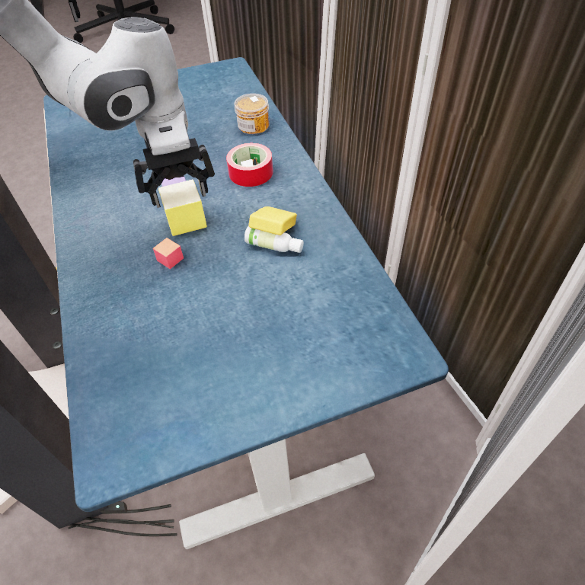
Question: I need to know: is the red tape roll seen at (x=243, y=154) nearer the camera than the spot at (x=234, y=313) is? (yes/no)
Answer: No

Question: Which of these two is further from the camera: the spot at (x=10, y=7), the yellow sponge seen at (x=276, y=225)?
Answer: yellow sponge seen at (x=276, y=225)

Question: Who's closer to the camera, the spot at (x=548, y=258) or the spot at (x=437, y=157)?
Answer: spot at (x=548, y=258)

